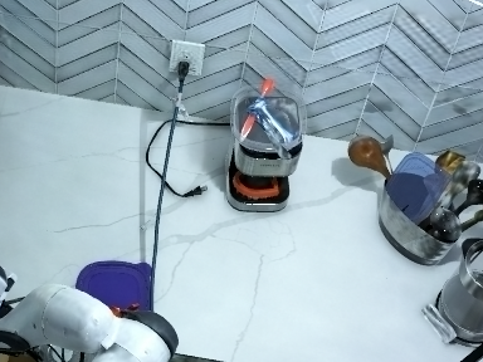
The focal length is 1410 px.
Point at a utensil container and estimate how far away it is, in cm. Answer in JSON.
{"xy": [421, 241], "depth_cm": 320.6}
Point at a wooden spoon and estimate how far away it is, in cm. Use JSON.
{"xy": [362, 148], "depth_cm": 320.3}
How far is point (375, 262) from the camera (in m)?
3.29
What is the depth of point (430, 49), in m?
3.15
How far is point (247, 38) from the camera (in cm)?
322.9
